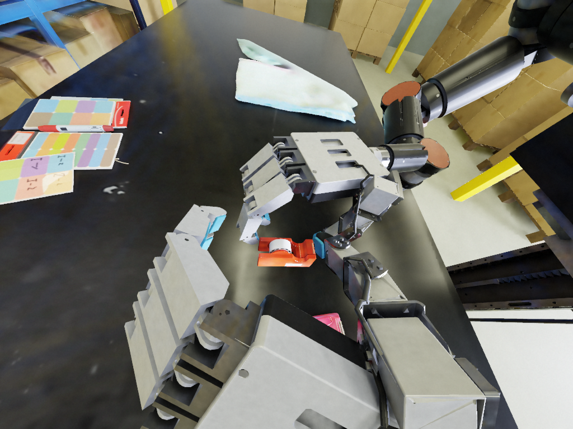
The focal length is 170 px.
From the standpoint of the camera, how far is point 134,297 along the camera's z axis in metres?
0.303

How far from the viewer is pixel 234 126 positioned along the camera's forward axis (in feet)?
1.930

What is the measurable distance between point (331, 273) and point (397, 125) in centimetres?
36.1

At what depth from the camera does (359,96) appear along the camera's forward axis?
88.8 centimetres

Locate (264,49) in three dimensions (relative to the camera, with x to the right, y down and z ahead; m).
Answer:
(-0.124, -0.929, 0.961)

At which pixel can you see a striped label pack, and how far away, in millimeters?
[103,152], 438 millimeters

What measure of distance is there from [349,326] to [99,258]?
0.497m

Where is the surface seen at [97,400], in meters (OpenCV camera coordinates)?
(-0.263, 0.259, 0.238)

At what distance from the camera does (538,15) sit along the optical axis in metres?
0.337

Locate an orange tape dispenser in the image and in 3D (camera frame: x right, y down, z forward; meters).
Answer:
[297,251], at (0.019, 0.064, 0.293)

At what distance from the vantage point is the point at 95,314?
28.2 cm

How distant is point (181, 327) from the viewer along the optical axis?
3.67 inches

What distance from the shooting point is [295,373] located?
8.0cm

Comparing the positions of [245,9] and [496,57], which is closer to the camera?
[496,57]

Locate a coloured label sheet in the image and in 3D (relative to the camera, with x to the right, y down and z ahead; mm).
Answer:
(31, 176), at (-559, -84, 374)

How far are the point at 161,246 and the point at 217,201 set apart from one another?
150 millimetres

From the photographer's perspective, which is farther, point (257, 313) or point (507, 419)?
point (507, 419)

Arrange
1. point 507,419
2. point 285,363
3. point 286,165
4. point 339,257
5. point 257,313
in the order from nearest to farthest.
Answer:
1. point 285,363
2. point 257,313
3. point 339,257
4. point 286,165
5. point 507,419

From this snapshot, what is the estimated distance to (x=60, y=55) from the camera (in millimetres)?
1077

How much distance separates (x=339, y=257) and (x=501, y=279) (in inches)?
25.83
